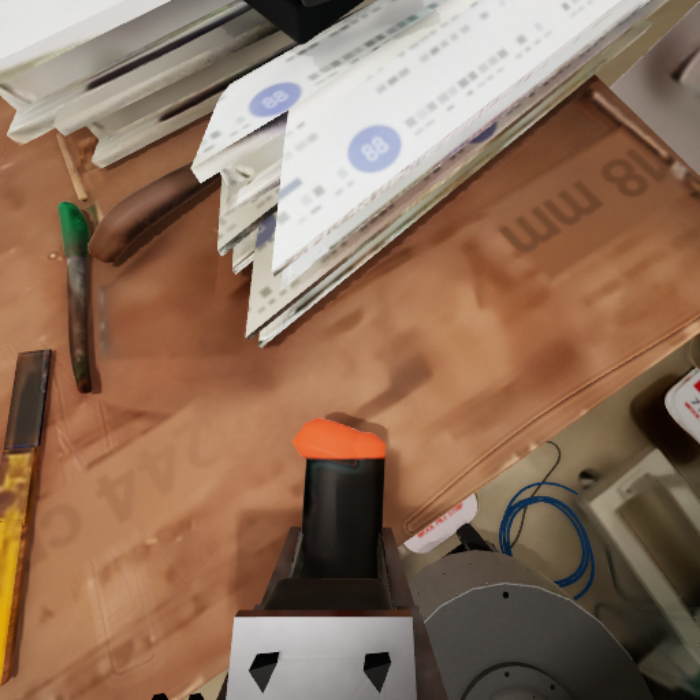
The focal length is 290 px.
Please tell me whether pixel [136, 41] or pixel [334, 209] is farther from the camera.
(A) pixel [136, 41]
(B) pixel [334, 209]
A
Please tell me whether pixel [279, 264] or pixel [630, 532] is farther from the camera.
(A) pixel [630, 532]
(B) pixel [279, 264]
A
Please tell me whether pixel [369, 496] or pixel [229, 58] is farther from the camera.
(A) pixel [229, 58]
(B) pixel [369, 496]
A
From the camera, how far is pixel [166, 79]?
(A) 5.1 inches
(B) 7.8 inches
B
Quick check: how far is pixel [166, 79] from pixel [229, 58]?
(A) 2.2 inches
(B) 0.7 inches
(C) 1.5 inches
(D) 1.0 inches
A
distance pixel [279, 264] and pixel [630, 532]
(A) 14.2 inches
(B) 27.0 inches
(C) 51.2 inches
C
